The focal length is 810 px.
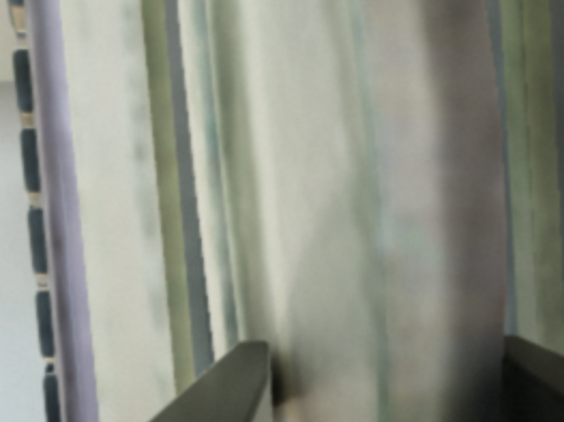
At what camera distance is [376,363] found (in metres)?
0.09

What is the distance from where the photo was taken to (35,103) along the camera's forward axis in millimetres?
235

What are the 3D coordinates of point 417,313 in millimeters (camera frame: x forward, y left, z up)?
(89, -15, -11)

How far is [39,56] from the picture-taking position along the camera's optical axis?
0.766 ft

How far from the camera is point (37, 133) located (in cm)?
23.4

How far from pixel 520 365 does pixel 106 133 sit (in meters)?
0.12

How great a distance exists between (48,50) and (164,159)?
55mm

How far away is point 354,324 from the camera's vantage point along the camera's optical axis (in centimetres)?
9.1

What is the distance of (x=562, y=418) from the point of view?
0.08m

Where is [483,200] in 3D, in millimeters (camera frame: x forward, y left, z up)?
(95, -23, 1)

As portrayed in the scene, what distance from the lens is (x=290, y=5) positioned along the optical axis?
9.8 centimetres

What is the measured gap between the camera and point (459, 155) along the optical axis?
0.09 metres

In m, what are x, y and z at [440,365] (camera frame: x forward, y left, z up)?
(0.092, -0.018, -0.018)

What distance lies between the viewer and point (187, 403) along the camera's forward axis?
81 mm
